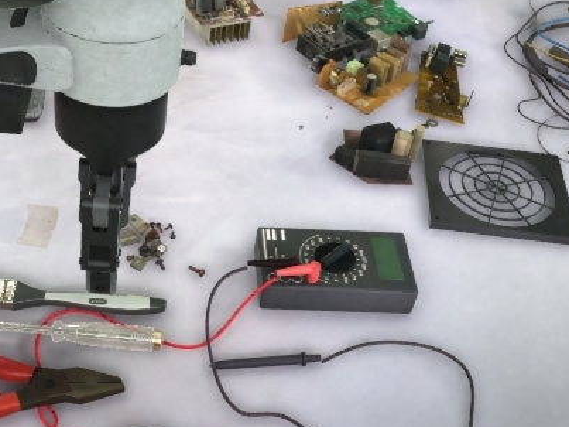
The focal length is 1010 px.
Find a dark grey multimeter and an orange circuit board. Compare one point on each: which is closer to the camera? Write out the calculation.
Dark grey multimeter: pixel (309, 275), depth ≈ 83.7 cm
Orange circuit board: pixel (359, 79), depth ≈ 110.0 cm
Compare the depths: 83.7 < 110.0
Closer: dark grey multimeter
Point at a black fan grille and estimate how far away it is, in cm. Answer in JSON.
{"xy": [446, 219], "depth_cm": 94.1}
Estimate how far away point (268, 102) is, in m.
1.06
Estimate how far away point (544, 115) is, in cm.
109.0
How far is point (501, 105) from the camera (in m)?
1.10
